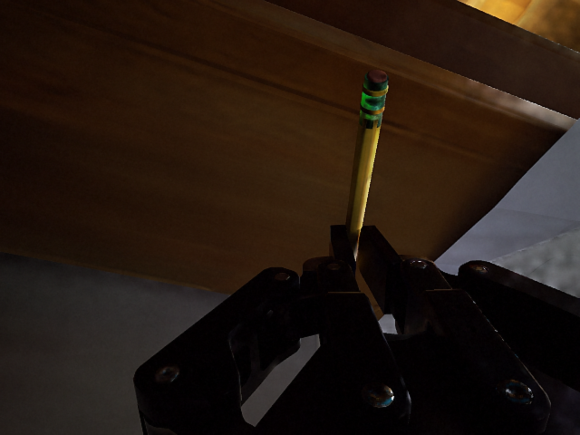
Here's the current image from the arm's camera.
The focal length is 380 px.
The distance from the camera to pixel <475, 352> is 0.08 m.
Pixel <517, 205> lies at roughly 0.21 m from the camera.
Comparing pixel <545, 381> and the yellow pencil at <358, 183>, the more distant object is the yellow pencil at <358, 183>.
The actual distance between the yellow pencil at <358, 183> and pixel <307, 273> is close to 0.04 m.
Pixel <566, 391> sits 0.08 m from the camera.
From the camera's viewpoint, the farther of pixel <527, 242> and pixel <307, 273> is pixel <527, 242>.
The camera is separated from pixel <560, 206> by 0.21 m.
